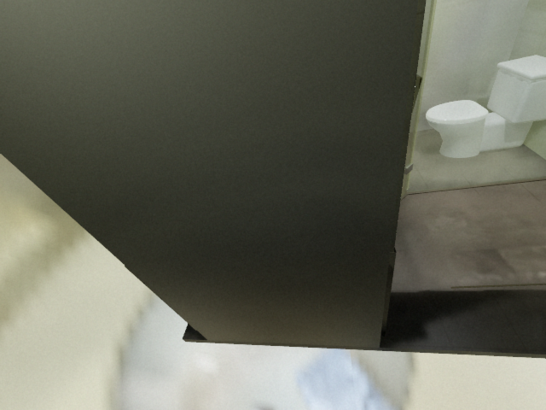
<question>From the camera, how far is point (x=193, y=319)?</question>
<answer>Point (x=193, y=319) is at a depth of 1278 mm.</answer>
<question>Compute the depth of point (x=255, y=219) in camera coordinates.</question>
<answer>Seen from the camera, point (x=255, y=219) lies at a depth of 696 mm.</answer>
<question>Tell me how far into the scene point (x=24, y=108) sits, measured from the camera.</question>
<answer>From the lens, point (x=24, y=108) is about 540 mm away.</answer>
